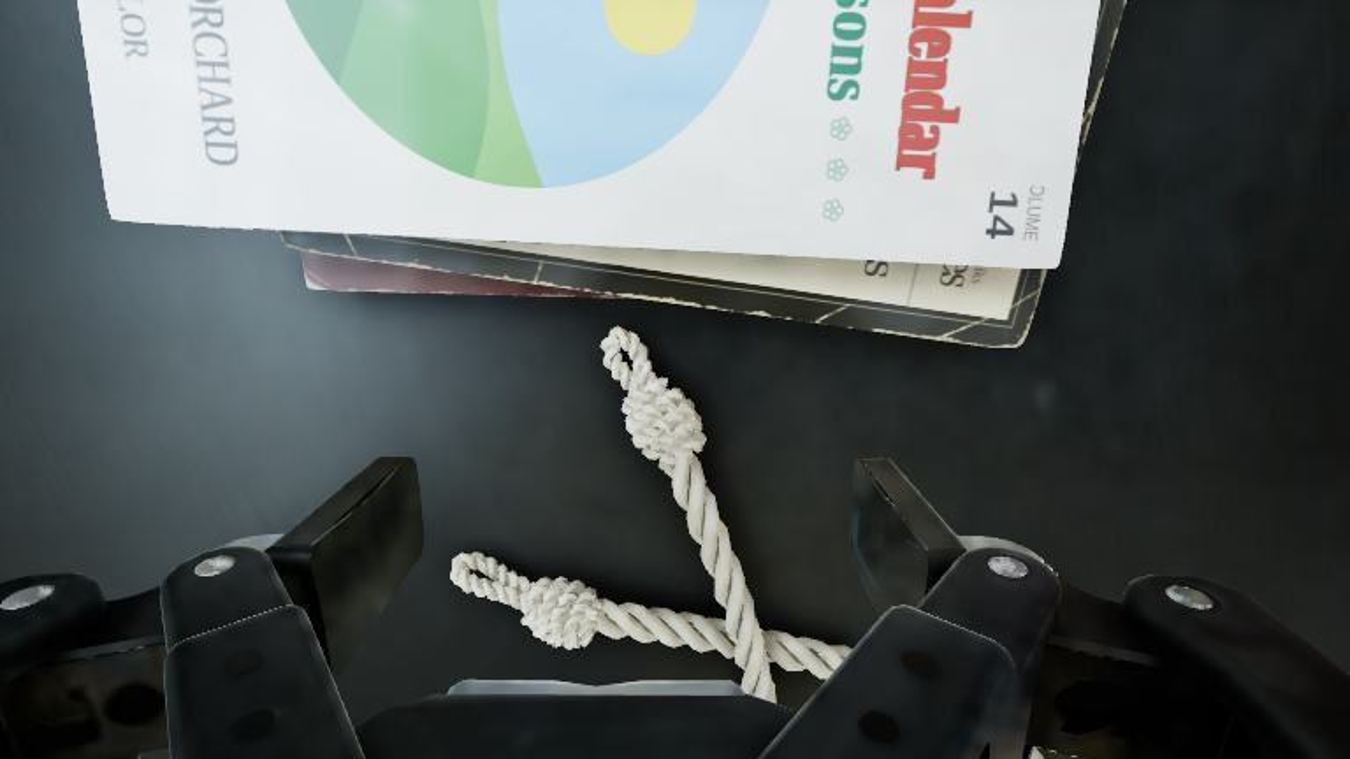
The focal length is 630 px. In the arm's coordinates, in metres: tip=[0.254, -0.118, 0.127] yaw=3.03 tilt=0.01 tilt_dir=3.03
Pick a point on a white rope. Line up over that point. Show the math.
White rope: pixel (651, 427)
Spot straight below the gripper: (644, 421)
Offset right in the image ≈ 0.001 m
Offset up in the image ≈ -0.002 m
Image right, in the arm's axes = (cos(yaw), sin(yaw)) = (cos(3.03), sin(3.03)) = (-0.994, 0.111)
Image up, in the arm's axes = (-sin(yaw), cos(yaw)) = (-0.111, -0.994)
Move = offset right × image right + offset up × image up = 0.001 × (-0.994, 0.111) + (-0.002) × (-0.111, -0.994) = (-0.001, 0.002) m
New position = tip + move = (0.254, -0.118) + (-0.001, 0.002) = (0.253, -0.116) m
Distance to move = √((-0.001)² + 0.002²) = 0.002 m
Lined up to begin with (within 0.02 m)? 0.002 < 0.02, so yes
